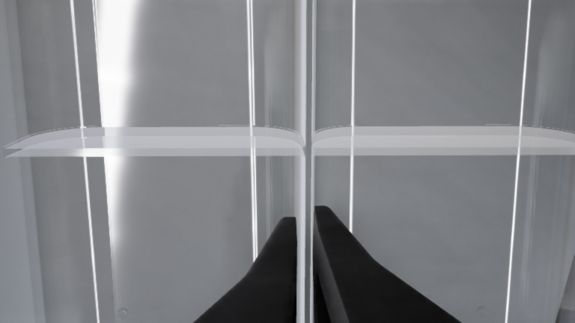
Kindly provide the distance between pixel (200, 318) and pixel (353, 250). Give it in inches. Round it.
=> 1 inch
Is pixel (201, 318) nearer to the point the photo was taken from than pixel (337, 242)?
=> yep
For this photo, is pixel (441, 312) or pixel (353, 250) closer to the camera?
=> pixel (441, 312)
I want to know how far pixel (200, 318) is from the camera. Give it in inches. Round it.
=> 3 inches
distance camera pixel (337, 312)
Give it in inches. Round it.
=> 3 inches
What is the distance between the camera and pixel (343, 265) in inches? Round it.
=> 4 inches
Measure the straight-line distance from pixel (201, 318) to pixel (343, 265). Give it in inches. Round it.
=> 1 inch
